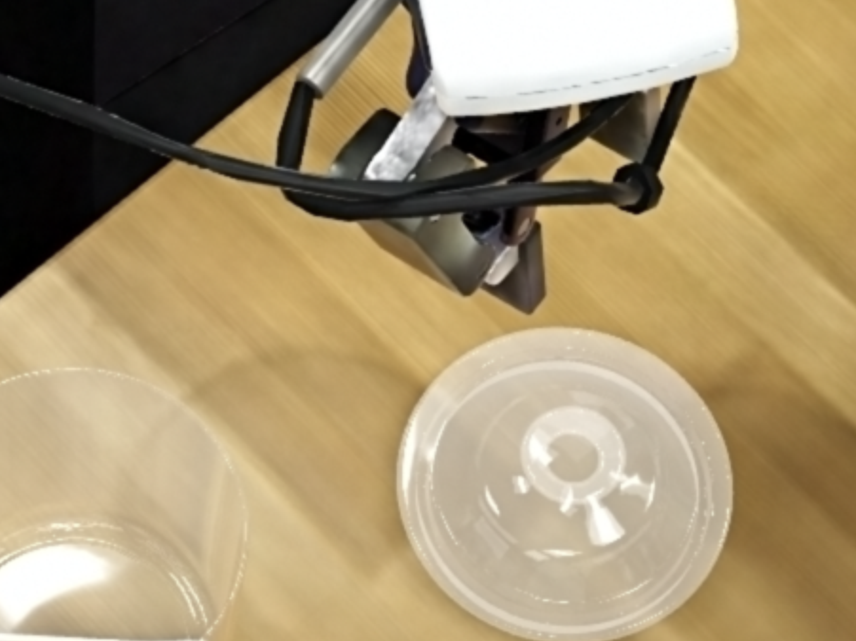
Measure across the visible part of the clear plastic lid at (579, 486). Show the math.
Real size ≈ 9.3 cm
Endpoints: (396, 486), (732, 486)
Size in pixels = 732 - 396 = 336 px
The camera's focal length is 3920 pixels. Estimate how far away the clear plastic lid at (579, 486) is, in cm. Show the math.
Distance from the camera = focal length × real size / size in pixels = 3920 × 9.3 / 336 = 108.5 cm
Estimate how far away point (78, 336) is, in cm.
110.5
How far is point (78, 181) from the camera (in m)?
1.794
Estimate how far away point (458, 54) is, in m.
0.800
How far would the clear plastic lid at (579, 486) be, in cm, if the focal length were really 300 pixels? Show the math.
Distance from the camera = focal length × real size / size in pixels = 300 × 9.3 / 336 = 8.3 cm
